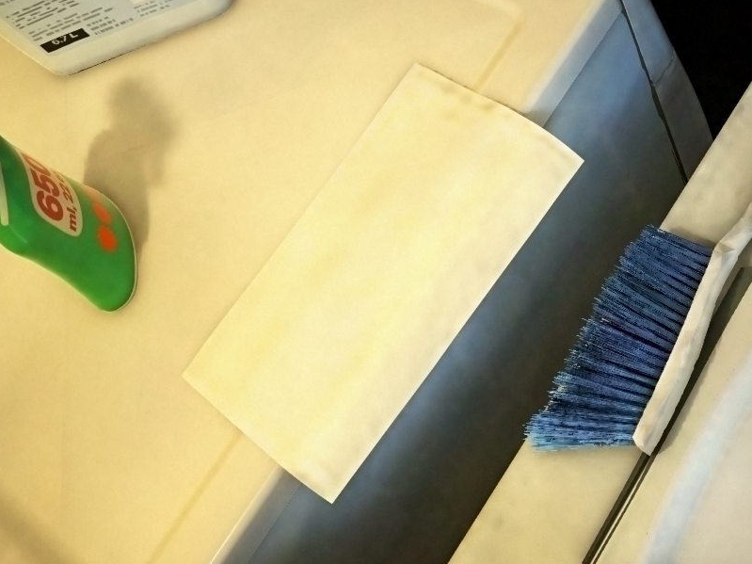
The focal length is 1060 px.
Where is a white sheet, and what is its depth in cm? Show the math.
Location: (402, 281)
Endpoints: (254, 442), (504, 106)
Apparent size = sqrt((504 - 254)**2 + (442 - 106)**2) = 419 px
True size ~ 28.7 cm
Depth = focal length * true size / apparent size = 1060 * 28.7 / 419 = 72.6 cm
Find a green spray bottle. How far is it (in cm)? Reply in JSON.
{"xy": [40, 218], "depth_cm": 74.1}
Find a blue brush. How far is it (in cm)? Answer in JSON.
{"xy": [647, 406], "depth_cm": 66.6}
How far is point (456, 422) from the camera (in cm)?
87.7
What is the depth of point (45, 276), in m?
0.867
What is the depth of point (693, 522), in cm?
66.3
